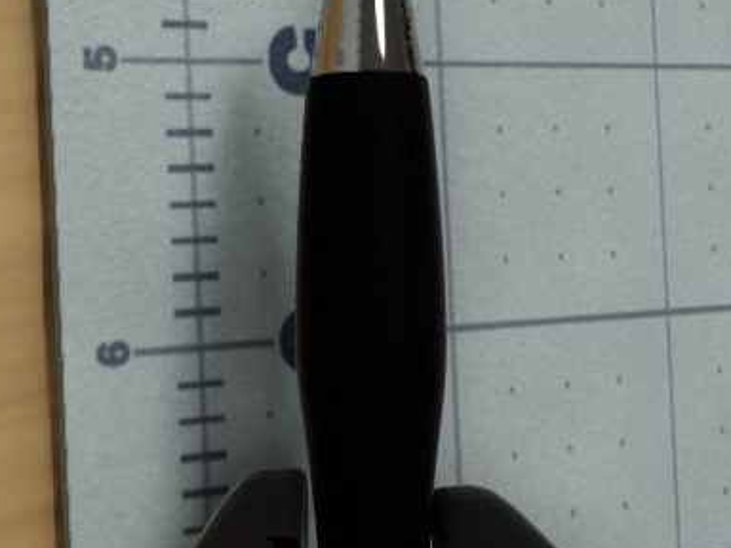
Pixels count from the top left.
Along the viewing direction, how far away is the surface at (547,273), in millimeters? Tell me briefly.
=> It's 152 mm away.
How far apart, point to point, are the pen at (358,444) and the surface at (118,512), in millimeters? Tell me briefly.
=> Close to 27 mm.
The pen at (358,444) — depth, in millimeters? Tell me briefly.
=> 118 mm or so.
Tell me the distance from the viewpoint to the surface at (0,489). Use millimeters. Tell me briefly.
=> Its depth is about 132 mm.
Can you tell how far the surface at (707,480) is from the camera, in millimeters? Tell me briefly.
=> 161 mm, roughly.
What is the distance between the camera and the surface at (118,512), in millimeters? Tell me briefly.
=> Looks like 133 mm.
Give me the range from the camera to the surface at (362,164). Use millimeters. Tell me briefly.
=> The depth is 118 mm.
